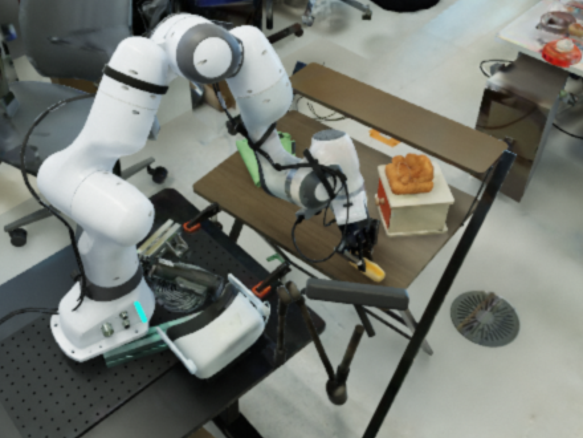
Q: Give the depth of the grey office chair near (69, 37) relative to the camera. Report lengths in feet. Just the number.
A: 8
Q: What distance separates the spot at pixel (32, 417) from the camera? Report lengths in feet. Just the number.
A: 4
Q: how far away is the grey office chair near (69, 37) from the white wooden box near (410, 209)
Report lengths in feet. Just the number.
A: 5
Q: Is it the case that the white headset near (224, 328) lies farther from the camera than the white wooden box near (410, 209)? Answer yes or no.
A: No.
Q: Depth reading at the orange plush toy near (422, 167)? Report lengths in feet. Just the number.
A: 5
